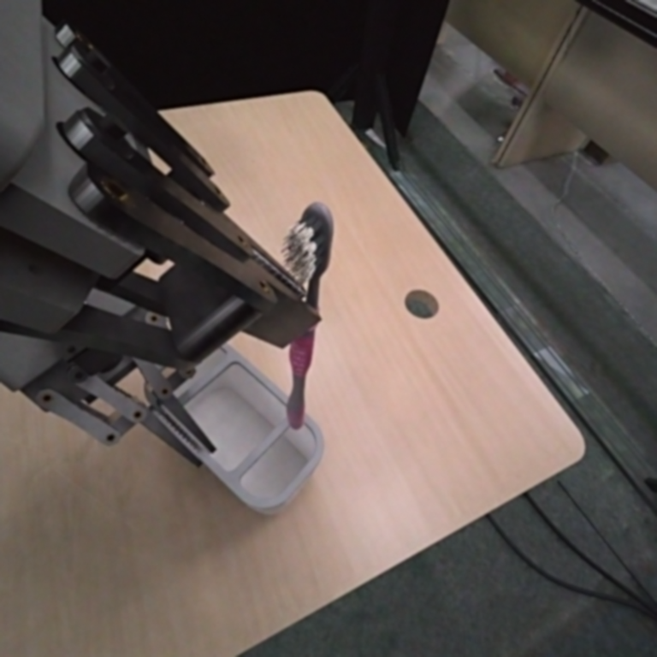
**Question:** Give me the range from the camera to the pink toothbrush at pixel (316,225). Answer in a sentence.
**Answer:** It's about 12.7 cm away.

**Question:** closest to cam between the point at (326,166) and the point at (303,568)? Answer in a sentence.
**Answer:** The point at (303,568) is closest.

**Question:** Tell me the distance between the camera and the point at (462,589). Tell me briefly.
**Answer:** Maybe 84.1 cm.

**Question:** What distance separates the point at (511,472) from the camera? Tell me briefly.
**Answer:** 40.2 cm, roughly.

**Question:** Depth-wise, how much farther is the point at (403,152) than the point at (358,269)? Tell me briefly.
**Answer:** Close to 116.0 cm.

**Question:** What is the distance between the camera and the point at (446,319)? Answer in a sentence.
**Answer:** I'd say 50.0 cm.

